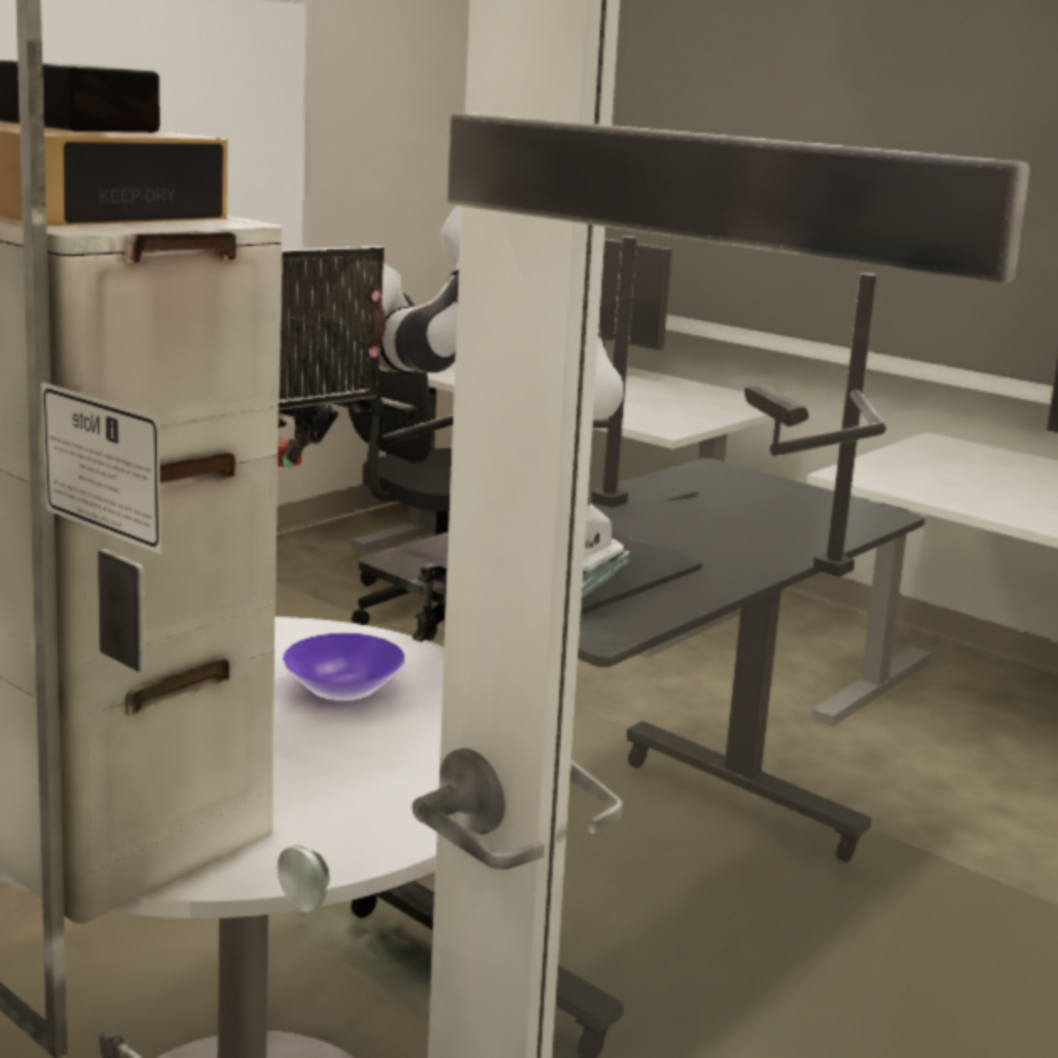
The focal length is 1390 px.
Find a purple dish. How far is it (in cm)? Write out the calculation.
Pixel: (325, 664)
Endpoints: (286, 667), (400, 667)
Size in the image = 400 - 286 = 114 px
Physical size ≈ 18.7 cm
Distance = focal length · physical size / size in the image = 1390 · 18.7 / 114 = 228.0 cm
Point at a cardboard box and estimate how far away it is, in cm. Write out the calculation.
Pixel: (147, 189)
Endpoints: (135, 133), (135, 222)
Size in the image = 222 - 133 = 89 px
Physical size ≈ 10.2 cm
Distance = focal length · physical size / size in the image = 1390 · 10.2 / 89 = 159.3 cm
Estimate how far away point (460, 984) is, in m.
1.577
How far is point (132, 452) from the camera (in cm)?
139.6
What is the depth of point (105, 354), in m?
1.526
